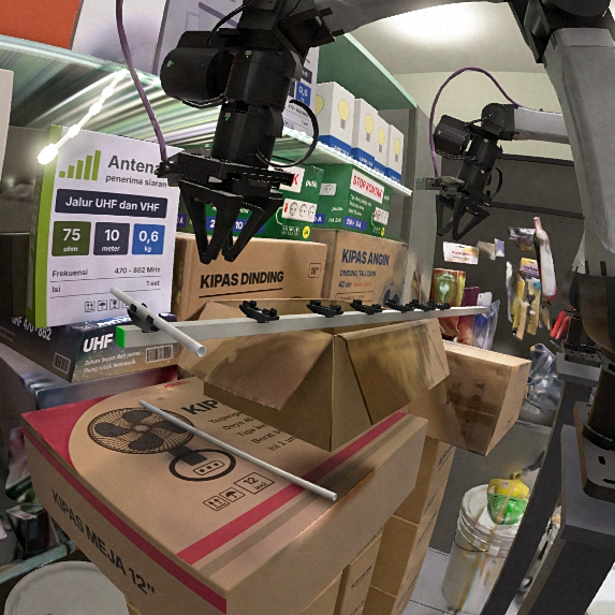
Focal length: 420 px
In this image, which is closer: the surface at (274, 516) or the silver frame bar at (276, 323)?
The surface at (274, 516)

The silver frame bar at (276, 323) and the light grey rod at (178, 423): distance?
18.1 centimetres

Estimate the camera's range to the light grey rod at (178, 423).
46.3 centimetres

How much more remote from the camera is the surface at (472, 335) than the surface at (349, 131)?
28.8 centimetres

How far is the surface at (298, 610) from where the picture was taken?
32.4 centimetres

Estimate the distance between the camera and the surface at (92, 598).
63.3 centimetres

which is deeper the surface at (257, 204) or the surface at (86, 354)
The surface at (86, 354)

